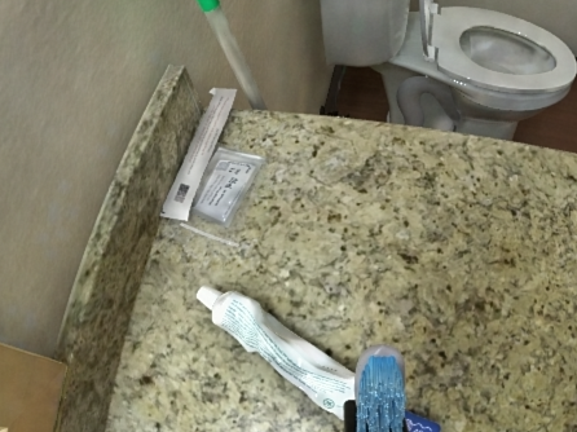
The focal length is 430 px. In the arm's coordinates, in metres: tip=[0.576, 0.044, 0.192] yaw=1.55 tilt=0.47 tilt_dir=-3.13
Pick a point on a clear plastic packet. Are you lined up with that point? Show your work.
Clear plastic packet: at (225, 206)
Where the gripper would land: (361, 416)
Error right in the image ≈ -0.133 m
Error up in the image ≈ 0.195 m
Image right, in the arm's axes = (cos(yaw), sin(yaw)) = (cos(1.55), sin(1.55)) = (0.021, 1.000)
Image up, in the arm's axes = (-sin(yaw), cos(yaw)) = (-1.000, 0.021)
Move = error right × image right + error up × image up = -0.133 × (0.021, 1.000) + 0.195 × (-1.000, 0.021) = (-0.198, -0.129) m
Target = tip + move = (0.576, 0.044) + (-0.198, -0.129) = (0.378, -0.085) m
Distance to move = √((-0.198)² + (-0.129)²) = 0.236 m
Lined up (within 0.02 m)? 0.236 ≥ 0.02, so no
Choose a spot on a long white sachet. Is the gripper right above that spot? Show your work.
Long white sachet: at (177, 207)
Where the gripper would land: (361, 416)
Error right in the image ≈ -0.183 m
Error up in the image ≈ 0.192 m
Image right, in the arm's axes = (cos(yaw), sin(yaw)) = (cos(1.55), sin(1.55)) = (0.021, 1.000)
Image up, in the arm's axes = (-sin(yaw), cos(yaw)) = (-1.000, 0.021)
Move = error right × image right + error up × image up = -0.183 × (0.021, 1.000) + 0.192 × (-1.000, 0.021) = (-0.196, -0.179) m
Target = tip + move = (0.576, 0.044) + (-0.196, -0.179) = (0.380, -0.135) m
Distance to move = √((-0.196)² + (-0.179)²) = 0.265 m
Lined up (within 0.02 m)? 0.265 ≥ 0.02, so no
